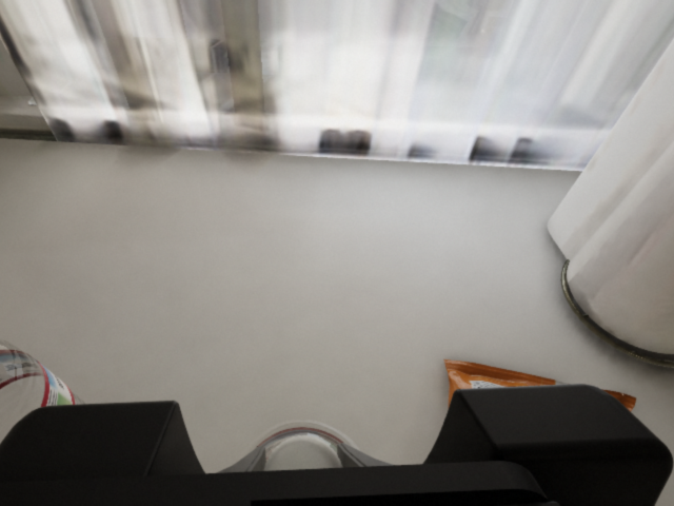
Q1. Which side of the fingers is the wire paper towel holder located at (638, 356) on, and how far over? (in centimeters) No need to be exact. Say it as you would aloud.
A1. Thirty-one centimetres to the right.

